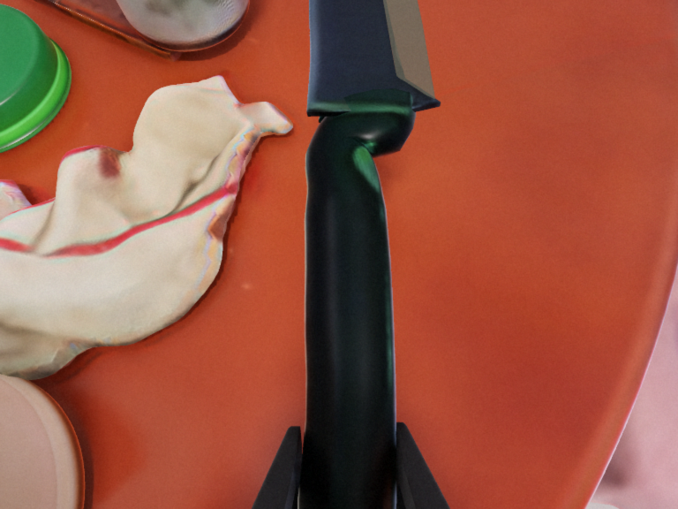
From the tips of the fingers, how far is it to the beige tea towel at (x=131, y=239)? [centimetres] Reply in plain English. Distance from the fingertips to the beige tea towel at (x=131, y=239): 14.7 cm.
